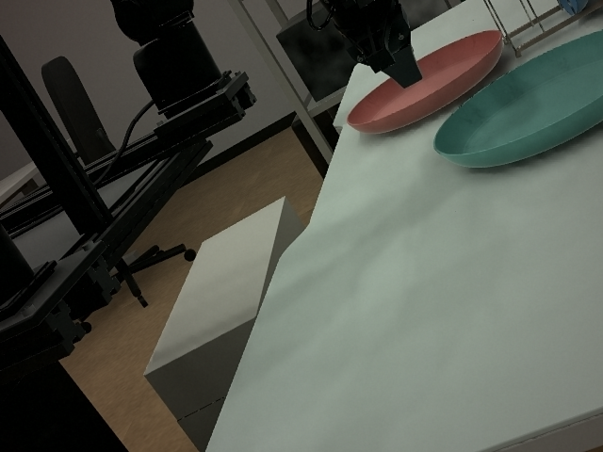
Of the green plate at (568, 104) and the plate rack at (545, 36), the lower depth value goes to the green plate.
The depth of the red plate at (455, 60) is 107.0 cm.
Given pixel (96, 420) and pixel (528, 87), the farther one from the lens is pixel (96, 420).
